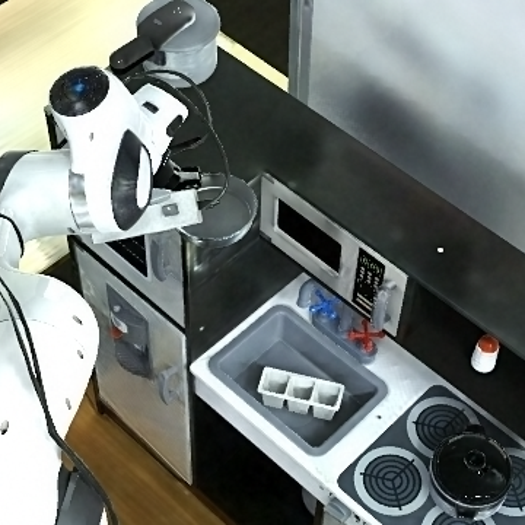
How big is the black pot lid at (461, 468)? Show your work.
Real span ≈ 12.1 cm
Edge pixels: (431, 468), (512, 468)
Span in pixels = 512 − 431 = 81 px
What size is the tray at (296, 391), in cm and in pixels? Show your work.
Real span ≈ 13.7 cm
Edge pixels: (259, 384), (341, 403)
Span in pixels = √((341 − 259)² + (403 − 384)²) = 84 px
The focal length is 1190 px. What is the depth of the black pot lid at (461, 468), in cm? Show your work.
Distance from the camera = focal length × real span ÷ span in pixels = 1190 × 12.1 ÷ 81 = 177.8 cm
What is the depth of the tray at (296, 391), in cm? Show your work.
Distance from the camera = focal length × real span ÷ span in pixels = 1190 × 13.7 ÷ 84 = 194.1 cm
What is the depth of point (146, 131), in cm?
138.1
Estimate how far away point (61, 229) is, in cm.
130.9
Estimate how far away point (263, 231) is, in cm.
185.1
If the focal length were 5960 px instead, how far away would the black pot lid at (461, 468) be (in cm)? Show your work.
Distance from the camera = focal length × real span ÷ span in pixels = 5960 × 12.1 ÷ 81 = 890.3 cm
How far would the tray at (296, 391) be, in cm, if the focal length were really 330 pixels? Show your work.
Distance from the camera = focal length × real span ÷ span in pixels = 330 × 13.7 ÷ 84 = 53.8 cm
